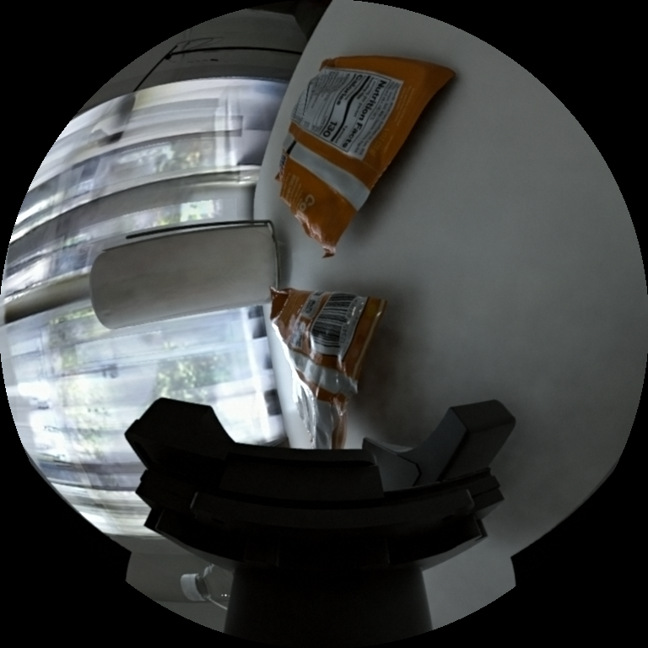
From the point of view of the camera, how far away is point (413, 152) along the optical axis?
7.9 centimetres

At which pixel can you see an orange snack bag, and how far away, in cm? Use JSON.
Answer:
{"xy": [325, 364], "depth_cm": 12.5}

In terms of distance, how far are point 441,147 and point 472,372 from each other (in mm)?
96

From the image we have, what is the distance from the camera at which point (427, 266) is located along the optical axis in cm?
9.1

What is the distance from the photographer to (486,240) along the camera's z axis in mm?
62

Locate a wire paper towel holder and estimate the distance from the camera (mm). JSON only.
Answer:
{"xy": [155, 231], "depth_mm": 238}

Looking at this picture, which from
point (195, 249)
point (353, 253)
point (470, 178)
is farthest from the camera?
point (195, 249)

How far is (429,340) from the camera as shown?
0.097m

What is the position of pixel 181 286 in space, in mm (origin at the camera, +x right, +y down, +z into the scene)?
(-180, -47, 241)

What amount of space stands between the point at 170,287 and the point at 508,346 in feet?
1.041

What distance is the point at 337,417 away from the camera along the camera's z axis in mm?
129

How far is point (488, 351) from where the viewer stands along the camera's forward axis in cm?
6.9

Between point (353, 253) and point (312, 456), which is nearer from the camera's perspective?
point (312, 456)

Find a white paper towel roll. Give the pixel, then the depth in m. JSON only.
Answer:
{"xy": [221, 261], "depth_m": 0.256}

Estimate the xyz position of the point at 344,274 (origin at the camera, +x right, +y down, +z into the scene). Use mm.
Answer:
(15, -36, 160)

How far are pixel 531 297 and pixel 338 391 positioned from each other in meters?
0.103

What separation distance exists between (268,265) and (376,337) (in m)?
0.200

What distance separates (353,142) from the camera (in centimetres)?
9.1

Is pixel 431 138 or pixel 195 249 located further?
pixel 195 249

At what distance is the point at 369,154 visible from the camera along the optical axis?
93 mm
